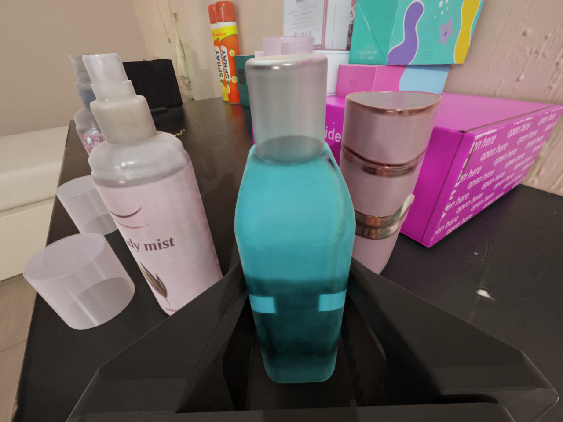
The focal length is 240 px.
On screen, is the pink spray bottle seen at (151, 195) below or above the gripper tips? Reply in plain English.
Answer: The pink spray bottle seen at (151, 195) appears above the gripper tips in the photo.
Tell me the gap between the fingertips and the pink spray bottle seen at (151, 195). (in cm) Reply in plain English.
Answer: Around 8.0 centimeters to the pink spray bottle seen at (151, 195).
